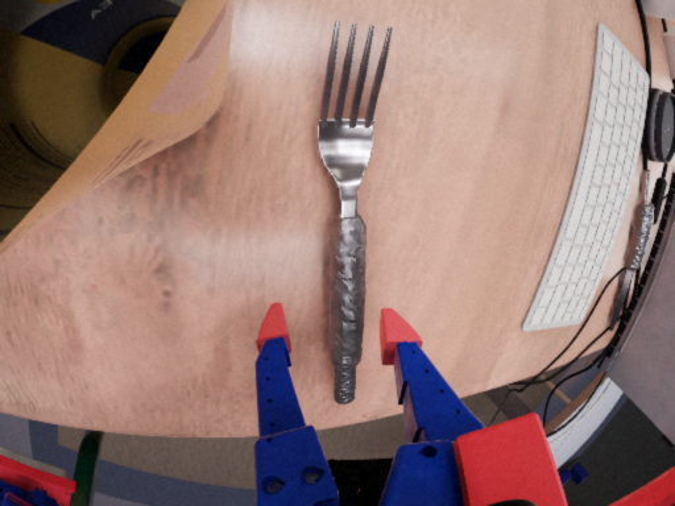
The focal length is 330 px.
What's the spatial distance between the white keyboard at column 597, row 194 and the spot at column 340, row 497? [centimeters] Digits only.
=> 29.2
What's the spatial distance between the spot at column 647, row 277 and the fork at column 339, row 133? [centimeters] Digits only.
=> 50.4
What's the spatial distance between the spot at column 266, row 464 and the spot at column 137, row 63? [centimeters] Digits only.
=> 14.0
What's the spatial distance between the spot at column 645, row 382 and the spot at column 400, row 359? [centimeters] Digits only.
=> 49.3
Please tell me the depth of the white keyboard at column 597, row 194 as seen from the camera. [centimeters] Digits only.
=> 22.2
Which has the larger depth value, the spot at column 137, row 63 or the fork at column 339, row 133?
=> fork at column 339, row 133
